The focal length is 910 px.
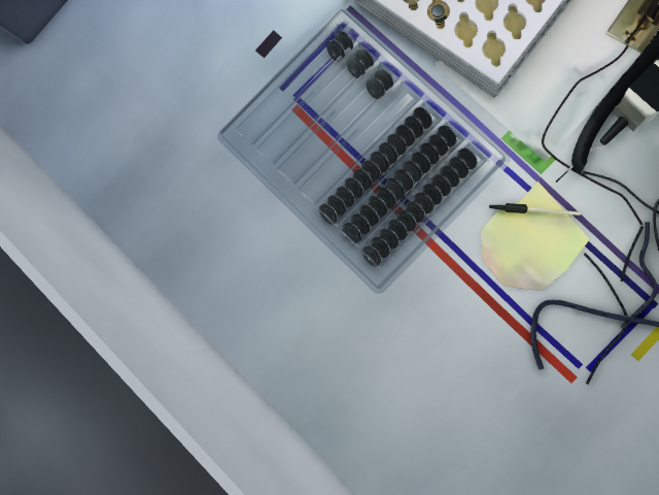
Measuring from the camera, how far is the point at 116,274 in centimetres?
115.4

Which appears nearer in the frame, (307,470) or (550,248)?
(307,470)

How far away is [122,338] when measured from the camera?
0.909m

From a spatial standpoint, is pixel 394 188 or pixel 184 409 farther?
pixel 394 188

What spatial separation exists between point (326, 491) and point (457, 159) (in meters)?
0.476

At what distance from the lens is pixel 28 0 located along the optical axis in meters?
1.341

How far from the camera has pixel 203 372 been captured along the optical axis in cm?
108.8

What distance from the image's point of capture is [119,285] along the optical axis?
3.665 feet

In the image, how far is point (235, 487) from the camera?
0.811 meters

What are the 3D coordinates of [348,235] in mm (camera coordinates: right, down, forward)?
(27, -17, 1277)

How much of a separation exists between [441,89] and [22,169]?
1.936 ft

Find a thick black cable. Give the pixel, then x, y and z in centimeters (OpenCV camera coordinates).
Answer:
(621, 84), at (40.1, -22.4, 125.3)

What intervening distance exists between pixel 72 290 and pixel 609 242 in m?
0.718

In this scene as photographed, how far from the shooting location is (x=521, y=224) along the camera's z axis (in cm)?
125.6

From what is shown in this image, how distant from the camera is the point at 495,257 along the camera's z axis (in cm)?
125.4

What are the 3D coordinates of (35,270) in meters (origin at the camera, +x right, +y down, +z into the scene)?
(-0.279, 0.022, 0.867)

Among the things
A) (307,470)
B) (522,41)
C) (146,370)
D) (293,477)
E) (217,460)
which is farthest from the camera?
(522,41)

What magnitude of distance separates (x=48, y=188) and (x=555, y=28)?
747 mm

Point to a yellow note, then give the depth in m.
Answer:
(538, 243), 1.249 m
